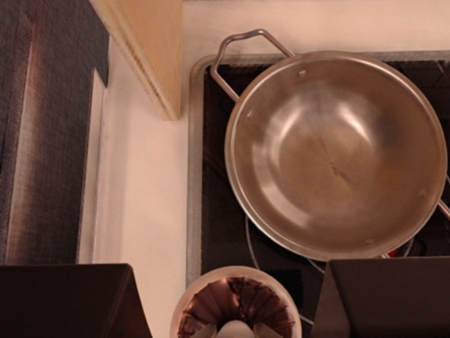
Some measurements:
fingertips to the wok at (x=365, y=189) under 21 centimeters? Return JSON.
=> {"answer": true}
